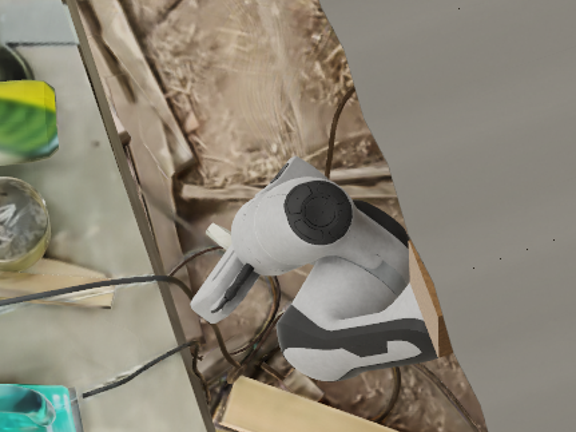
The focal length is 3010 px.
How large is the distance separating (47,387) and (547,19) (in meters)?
1.749

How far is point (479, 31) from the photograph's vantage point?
1.753m

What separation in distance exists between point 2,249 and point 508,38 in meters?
1.809

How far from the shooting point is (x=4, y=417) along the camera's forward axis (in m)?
3.376

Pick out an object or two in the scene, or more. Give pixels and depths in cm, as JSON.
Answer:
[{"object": "green bottle", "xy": [10, 115], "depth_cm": 348.4}]

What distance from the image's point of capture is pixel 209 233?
11.035 ft

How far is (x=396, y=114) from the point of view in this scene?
5.732 feet

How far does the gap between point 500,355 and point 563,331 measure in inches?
1.50

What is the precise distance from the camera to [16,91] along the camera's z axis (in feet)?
11.477

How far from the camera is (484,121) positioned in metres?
1.730

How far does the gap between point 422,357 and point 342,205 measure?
0.190 meters

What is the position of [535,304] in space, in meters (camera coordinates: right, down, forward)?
(0.139, 0.050, 1.701)

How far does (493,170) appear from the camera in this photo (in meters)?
1.726

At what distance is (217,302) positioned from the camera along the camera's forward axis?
3233 mm

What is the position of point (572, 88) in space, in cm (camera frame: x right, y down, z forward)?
(16.3, -7.3, 173.4)
